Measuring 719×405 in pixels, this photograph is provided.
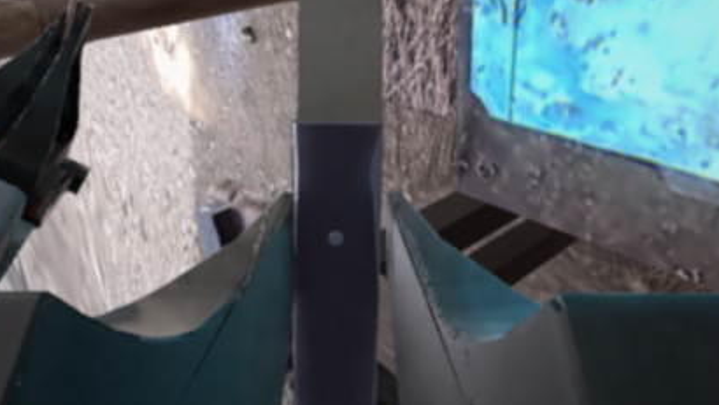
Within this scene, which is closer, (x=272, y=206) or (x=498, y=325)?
(x=498, y=325)

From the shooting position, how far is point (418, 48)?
103.7 cm

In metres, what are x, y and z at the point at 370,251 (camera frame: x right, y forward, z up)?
(0.003, 0.145, -0.011)

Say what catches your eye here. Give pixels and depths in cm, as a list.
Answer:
- knife (330, 295): 14.5 cm
- long thin stick (71, 7): 33.2 cm

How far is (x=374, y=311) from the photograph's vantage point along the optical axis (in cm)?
14.8

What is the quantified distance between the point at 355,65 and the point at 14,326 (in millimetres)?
111

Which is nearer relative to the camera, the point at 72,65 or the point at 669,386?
the point at 669,386

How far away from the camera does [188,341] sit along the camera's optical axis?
6.6cm

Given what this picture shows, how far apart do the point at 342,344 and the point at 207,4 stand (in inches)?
32.78

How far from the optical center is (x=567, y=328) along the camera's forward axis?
0.115 feet

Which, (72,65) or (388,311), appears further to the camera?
(388,311)

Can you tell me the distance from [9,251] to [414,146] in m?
0.893

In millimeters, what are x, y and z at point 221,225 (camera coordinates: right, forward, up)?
(-145, 678, -24)

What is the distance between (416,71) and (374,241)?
93.0cm

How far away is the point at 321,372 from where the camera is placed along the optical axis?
0.491 ft

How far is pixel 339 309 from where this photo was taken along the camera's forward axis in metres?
0.146

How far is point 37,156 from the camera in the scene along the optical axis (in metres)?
0.301

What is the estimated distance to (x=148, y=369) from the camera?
0.179 ft
